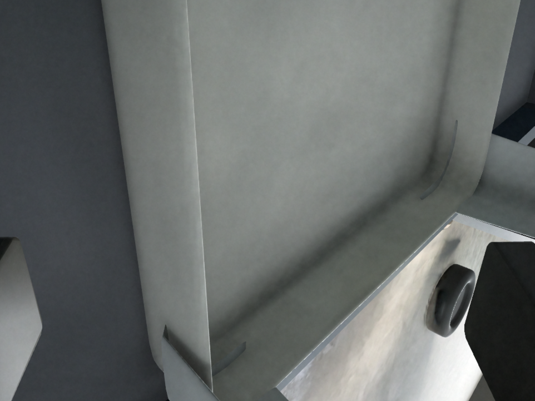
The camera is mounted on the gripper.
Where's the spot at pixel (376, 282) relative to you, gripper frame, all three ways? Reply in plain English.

The move is 8.4 cm to the right, 17.8 cm down and 19.6 cm forward.

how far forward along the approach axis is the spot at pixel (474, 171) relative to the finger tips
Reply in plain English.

About 32.8 cm.

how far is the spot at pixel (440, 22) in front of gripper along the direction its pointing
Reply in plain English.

The spot at pixel (440, 22): 33.8 cm.

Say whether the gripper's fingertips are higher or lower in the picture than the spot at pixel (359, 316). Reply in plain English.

In the picture, the gripper's fingertips appear higher than the spot at pixel (359, 316).

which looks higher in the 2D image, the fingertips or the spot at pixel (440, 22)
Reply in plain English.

In the 2D image, the spot at pixel (440, 22) appears higher than the fingertips.

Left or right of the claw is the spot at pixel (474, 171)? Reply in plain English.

Confirmed: right.

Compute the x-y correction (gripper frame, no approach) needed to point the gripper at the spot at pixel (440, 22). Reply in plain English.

In the end effector's frame, pointing the fingers straight at the spot at pixel (440, 22) calls for a shift of 14.6 cm to the right and 4.1 cm down.

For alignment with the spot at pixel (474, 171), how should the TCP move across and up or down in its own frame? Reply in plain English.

To line the gripper up with the spot at pixel (474, 171) in its own frame, it should move 19.5 cm to the right and 16.6 cm down.

